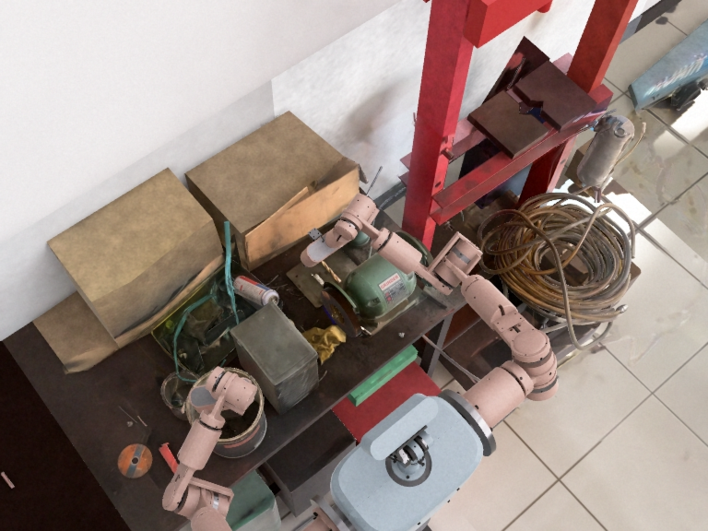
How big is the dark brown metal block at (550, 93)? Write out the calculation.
Physical span ≈ 21.9 cm
Endpoints: (528, 74), (578, 118)
Span in the image = √((578 − 528)² + (118 − 74)²) = 67 px
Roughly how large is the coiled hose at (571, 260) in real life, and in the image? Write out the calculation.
Physical span ≈ 50.9 cm
Endpoints: (517, 210), (625, 311)
Span in the image = √((625 − 517)² + (311 − 210)²) = 148 px
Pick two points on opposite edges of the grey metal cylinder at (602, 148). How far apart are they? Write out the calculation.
Physical span ≈ 10.4 cm
Endpoints: (592, 142), (618, 159)
Span in the image = √((618 − 592)² + (159 − 142)²) = 31 px
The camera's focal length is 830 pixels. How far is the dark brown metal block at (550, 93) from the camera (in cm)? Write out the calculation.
Distance = focal length × physical span ÷ span in the image = 830 × 21.9 ÷ 67 = 271.3 cm
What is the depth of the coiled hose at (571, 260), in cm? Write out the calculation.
Distance = focal length × physical span ÷ span in the image = 830 × 50.9 ÷ 148 = 285.5 cm
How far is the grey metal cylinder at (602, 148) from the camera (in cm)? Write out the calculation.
Distance = focal length × physical span ÷ span in the image = 830 × 10.4 ÷ 31 = 278.5 cm
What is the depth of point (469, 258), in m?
2.038
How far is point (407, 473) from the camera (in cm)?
161.9
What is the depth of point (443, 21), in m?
1.901
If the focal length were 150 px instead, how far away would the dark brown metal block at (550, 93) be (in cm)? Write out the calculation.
Distance = focal length × physical span ÷ span in the image = 150 × 21.9 ÷ 67 = 49.0 cm
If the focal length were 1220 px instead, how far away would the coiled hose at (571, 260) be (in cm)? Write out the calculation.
Distance = focal length × physical span ÷ span in the image = 1220 × 50.9 ÷ 148 = 419.6 cm
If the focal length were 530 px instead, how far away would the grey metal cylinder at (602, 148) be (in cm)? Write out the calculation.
Distance = focal length × physical span ÷ span in the image = 530 × 10.4 ÷ 31 = 177.8 cm
